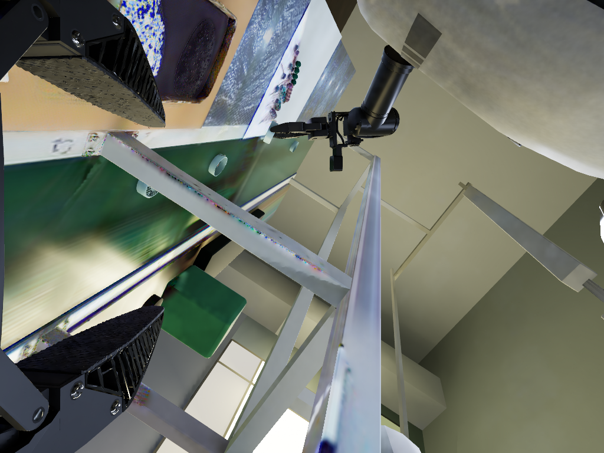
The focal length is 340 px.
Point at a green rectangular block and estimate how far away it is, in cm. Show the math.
Pixel: (200, 314)
Edges: (165, 288), (229, 330)
Size in pixels = √((229 − 165)² + (330 − 288)²) = 77 px
True size ≈ 27.4 cm
Depth = focal length × true size ÷ size in pixels = 340 × 27.4 ÷ 77 = 121.0 cm
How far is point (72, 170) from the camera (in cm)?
49.9
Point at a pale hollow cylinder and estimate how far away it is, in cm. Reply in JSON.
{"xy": [221, 163], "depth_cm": 101.7}
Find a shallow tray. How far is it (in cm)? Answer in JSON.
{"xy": [200, 10], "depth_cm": 50.1}
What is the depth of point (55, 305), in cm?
66.6
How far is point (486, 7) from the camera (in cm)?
22.2
